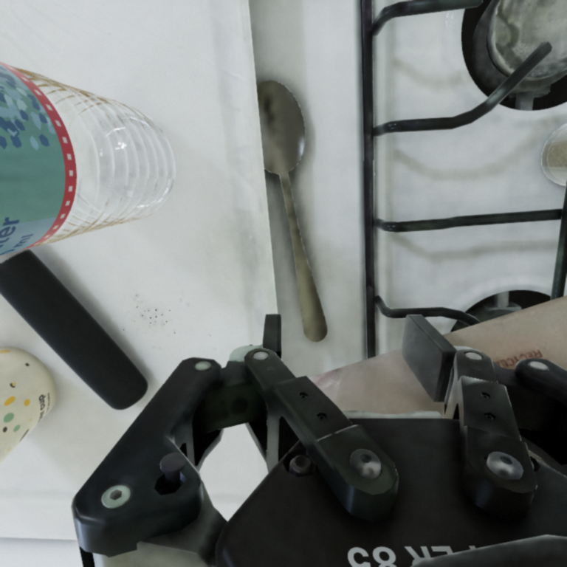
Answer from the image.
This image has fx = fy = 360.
Q1. which is deeper the point at <300, 150> or the point at <439, 250>
Options: the point at <439, 250> | the point at <300, 150>
A1. the point at <439, 250>

Q2. Tell me how far into the scene the stove grate at <384, 309> sits, measured from the camera.
Options: 171 mm | 344 mm | 487 mm | 243 mm
A2. 243 mm

Q3. Estimate depth: the potato masher at <58, 308>.
Options: 436 mm | 217 mm
A3. 217 mm

